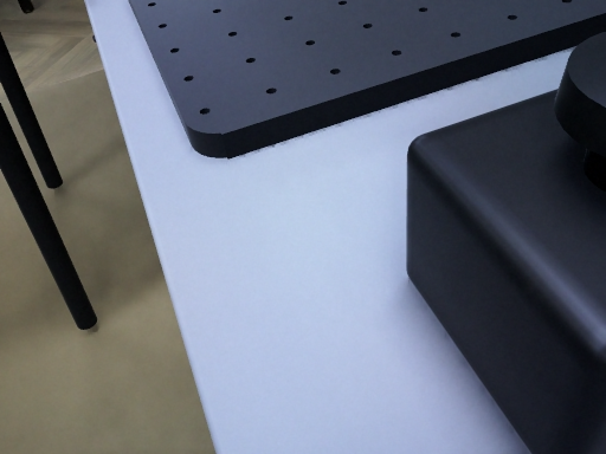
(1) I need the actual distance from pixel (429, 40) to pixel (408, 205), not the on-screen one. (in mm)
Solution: 139
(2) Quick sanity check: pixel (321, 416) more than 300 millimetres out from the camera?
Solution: No.
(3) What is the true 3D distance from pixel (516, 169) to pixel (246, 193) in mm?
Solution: 120
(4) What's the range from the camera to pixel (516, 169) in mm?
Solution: 146
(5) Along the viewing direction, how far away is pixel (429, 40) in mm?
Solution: 283
